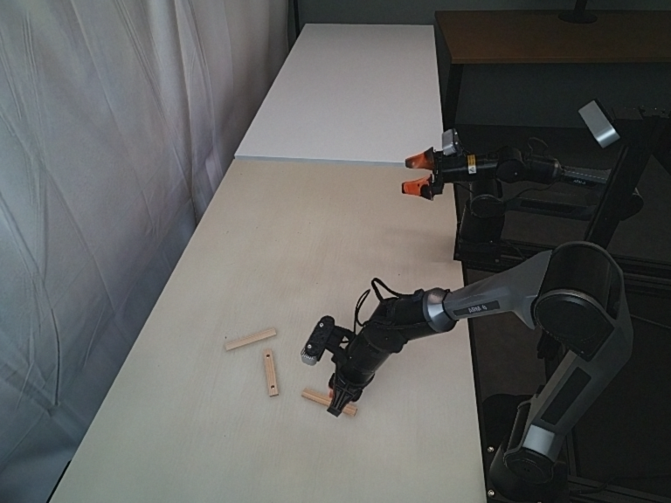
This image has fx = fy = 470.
Which one is deeper in the image, the wooden stick at (272,385) or point (264,193)? Format: JSON
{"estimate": "point (264,193)"}
Which one is deeper in the image, point (373,451) or point (463,334)? Format: JSON
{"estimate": "point (463,334)"}
Which one is deeper in the image, point (670,332) or point (251,6)? Format: JSON
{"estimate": "point (251,6)"}
